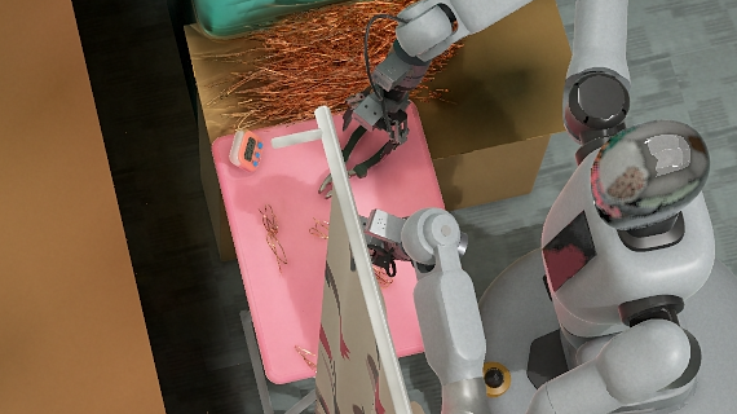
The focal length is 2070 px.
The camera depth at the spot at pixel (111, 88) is 4.53 m.
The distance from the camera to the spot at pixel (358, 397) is 2.85 m.
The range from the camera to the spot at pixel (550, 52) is 3.95 m.
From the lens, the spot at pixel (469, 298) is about 3.40 m away.
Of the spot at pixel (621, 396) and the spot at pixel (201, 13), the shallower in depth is the spot at pixel (621, 396).
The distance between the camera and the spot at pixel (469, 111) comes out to 3.89 m.
